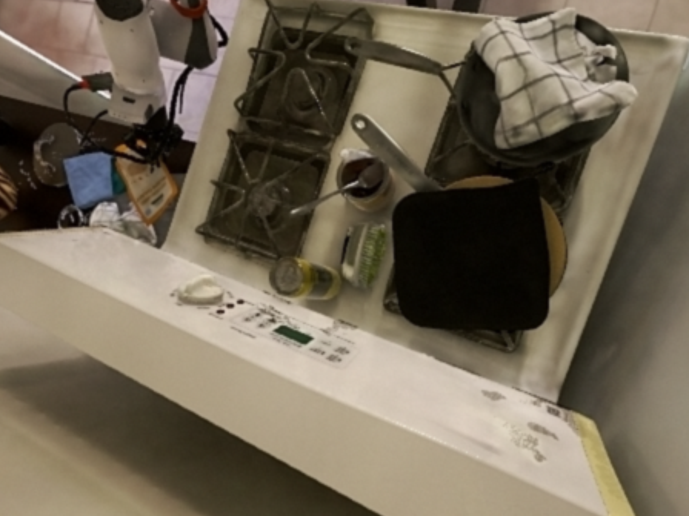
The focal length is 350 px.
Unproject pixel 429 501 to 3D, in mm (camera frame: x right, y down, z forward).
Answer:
(71, 203, 265)

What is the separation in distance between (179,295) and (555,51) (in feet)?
1.864

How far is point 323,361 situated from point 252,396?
7.5 cm

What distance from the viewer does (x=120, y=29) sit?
0.650m

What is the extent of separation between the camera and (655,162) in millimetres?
521

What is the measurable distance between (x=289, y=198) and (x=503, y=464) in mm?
558

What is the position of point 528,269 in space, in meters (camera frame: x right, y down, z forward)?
(0.209, 0.018, 0.379)

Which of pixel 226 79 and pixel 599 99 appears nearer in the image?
pixel 599 99

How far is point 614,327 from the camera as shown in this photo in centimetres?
44.5

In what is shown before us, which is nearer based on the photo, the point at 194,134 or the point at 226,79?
the point at 226,79

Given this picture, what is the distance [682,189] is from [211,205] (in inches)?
29.07

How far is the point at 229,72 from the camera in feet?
2.430

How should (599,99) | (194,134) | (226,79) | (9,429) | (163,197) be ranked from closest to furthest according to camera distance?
(599,99), (9,429), (226,79), (163,197), (194,134)

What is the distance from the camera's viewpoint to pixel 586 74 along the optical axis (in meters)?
0.450

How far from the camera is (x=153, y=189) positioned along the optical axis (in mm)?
936

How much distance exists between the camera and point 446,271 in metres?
0.412

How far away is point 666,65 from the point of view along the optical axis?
478 millimetres
